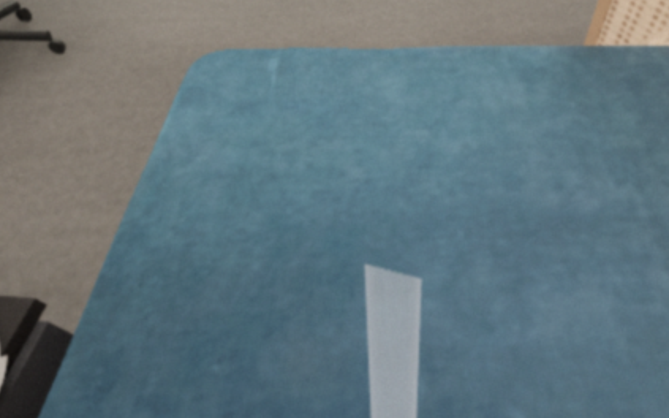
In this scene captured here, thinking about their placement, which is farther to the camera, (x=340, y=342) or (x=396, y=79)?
(x=396, y=79)

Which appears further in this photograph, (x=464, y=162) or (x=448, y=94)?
(x=448, y=94)

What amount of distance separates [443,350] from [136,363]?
0.825 feet

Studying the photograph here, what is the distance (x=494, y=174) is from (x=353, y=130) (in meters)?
0.171

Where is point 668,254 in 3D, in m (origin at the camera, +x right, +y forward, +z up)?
(0.316, 0.343, -0.041)

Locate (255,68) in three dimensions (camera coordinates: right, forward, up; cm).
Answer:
(-9.8, 58.6, 18.3)

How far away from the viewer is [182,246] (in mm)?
421

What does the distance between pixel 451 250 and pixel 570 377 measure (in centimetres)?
14.7

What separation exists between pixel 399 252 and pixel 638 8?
90.6 cm

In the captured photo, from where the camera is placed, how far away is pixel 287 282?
0.380 m

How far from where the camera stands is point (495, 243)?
376mm

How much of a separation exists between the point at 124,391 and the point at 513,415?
0.304 metres

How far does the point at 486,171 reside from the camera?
431 millimetres

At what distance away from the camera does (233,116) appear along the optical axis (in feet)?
1.742

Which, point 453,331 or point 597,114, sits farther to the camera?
point 597,114

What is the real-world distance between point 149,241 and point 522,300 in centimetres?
35.8

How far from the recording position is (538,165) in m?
0.428

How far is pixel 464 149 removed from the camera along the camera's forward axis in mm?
455

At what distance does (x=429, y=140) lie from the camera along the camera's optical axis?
470 millimetres

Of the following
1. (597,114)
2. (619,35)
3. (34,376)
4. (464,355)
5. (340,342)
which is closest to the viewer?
(464,355)

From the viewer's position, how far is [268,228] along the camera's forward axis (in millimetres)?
421

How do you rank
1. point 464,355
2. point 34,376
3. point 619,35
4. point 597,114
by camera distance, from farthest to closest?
point 619,35 → point 597,114 → point 34,376 → point 464,355

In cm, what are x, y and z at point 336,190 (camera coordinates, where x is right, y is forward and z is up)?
(0.5, 44.0, 1.8)
